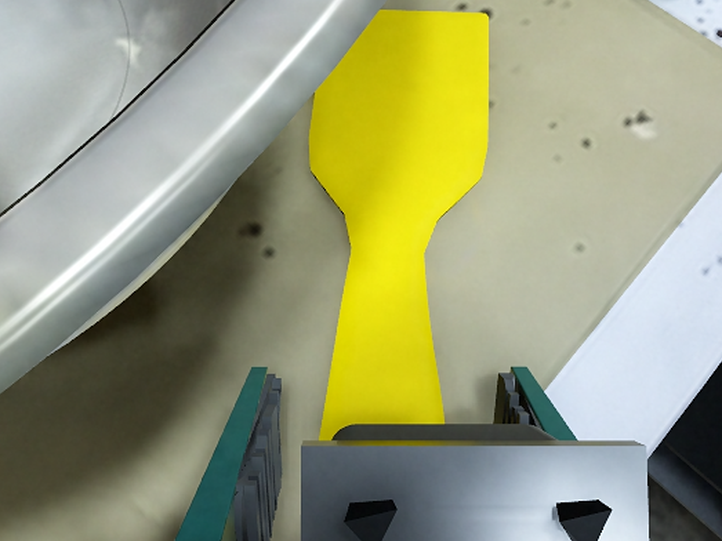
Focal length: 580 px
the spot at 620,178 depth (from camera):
19.4 centimetres
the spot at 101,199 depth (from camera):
4.5 centimetres
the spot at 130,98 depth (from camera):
19.8 centimetres
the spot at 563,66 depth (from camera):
20.9 centimetres
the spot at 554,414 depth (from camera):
12.5 centimetres
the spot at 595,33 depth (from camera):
21.4 centimetres
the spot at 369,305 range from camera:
17.4 centimetres
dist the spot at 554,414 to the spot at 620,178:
10.2 centimetres
